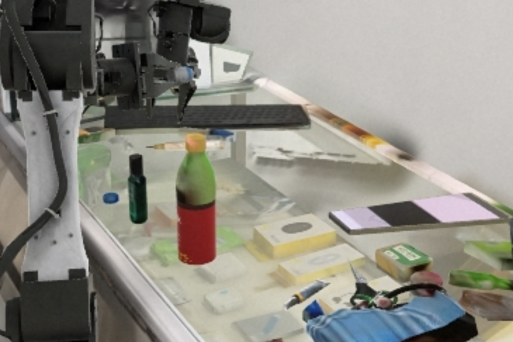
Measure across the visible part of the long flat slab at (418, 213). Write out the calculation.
True size ≈ 29.3 cm
Edge pixels: (331, 220), (497, 207)
Size in the image = √((497 − 331)² + (220 − 207)²) = 167 px
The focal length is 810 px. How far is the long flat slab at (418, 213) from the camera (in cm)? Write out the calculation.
Depth = focal length × true size ÷ size in the image = 810 × 29.3 ÷ 167 = 142.1 cm
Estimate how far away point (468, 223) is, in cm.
133.0
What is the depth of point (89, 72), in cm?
83.8
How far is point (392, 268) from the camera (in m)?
1.162
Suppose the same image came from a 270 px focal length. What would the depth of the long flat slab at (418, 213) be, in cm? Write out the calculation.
Depth = focal length × true size ÷ size in the image = 270 × 29.3 ÷ 167 = 47.4 cm
